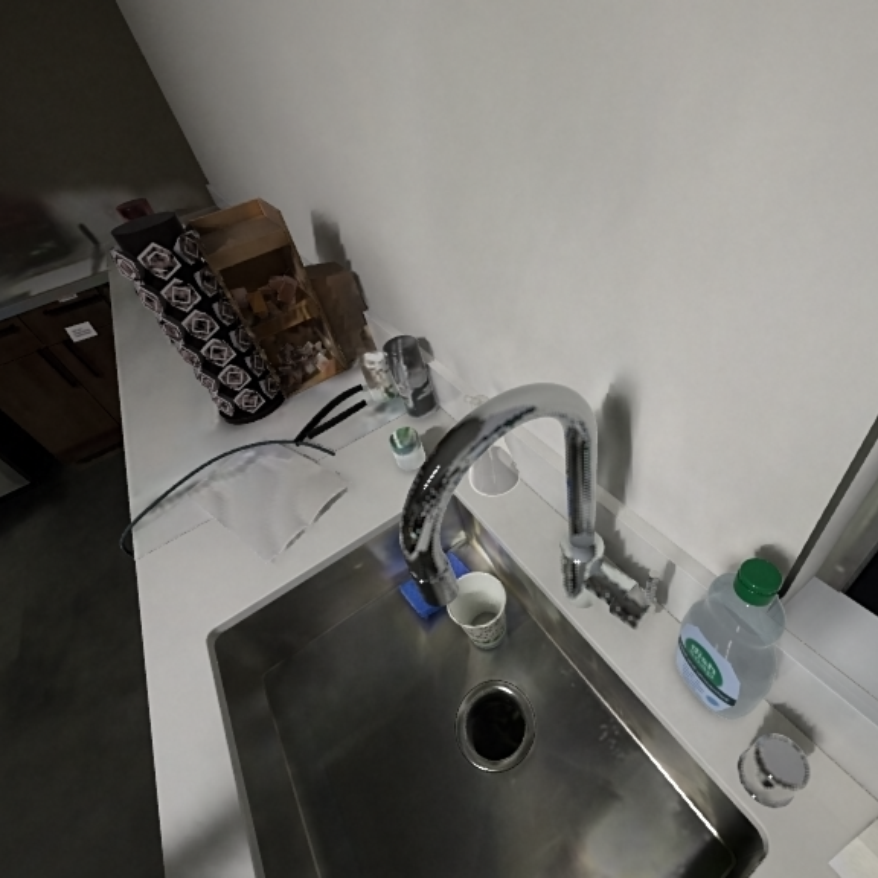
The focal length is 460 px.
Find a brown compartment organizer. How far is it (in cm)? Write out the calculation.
Location: (267, 294)
Edges: (236, 313), (306, 272)
Size in pixels = sqrt((306 - 236)**2 + (313 - 272)**2) = 81 px
Actual size ~ 15.8 cm
Distance from the camera = focal length * actual size / size in pixels = 460 * 15.8 / 81 = 89.7 cm
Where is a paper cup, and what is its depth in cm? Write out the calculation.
Location: (480, 593)
Edges: (476, 571), (476, 644)
Size in pixels = 644 - 571 = 73 px
Actual size ~ 11.3 cm
Distance from the camera = focal length * actual size / size in pixels = 460 * 11.3 / 73 = 71.2 cm
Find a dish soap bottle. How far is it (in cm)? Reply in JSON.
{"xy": [730, 627], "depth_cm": 38.0}
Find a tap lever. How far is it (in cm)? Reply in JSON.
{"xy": [636, 615], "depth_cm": 49.5}
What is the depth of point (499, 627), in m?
0.69
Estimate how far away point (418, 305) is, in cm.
81.3
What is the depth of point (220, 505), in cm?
82.5
